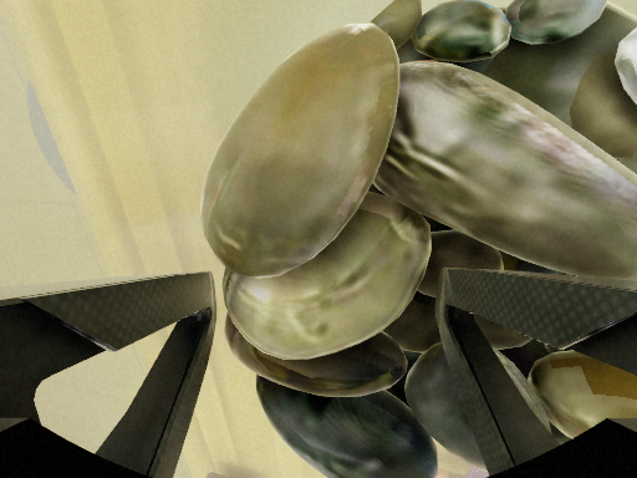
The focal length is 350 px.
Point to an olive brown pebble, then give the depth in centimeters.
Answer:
(306, 157), 7.0 centimeters

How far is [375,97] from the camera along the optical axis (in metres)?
0.068

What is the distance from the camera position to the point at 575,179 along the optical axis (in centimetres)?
6.6

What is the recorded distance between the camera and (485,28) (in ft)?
0.256

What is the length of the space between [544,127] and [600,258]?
0.029 meters

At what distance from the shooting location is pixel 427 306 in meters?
0.123

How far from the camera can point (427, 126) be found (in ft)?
0.240

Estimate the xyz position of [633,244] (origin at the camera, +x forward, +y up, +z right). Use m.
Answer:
(0.066, -0.001, 0.060)

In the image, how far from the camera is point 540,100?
87mm

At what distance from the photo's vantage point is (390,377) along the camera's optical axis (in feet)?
0.327

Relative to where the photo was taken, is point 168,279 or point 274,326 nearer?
point 168,279

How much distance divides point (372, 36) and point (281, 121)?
2.5cm

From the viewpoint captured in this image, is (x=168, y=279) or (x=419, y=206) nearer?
(x=168, y=279)

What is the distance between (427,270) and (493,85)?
0.178 ft

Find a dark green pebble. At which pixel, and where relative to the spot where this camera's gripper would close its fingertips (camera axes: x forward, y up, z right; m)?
(441,40), offset (-0.012, 0.063, 0.026)

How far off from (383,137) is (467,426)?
3.22 inches

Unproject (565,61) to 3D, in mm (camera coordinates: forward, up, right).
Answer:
(83, 42, 59)

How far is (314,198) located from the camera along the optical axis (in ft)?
0.231

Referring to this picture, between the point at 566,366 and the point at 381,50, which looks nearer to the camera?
the point at 381,50
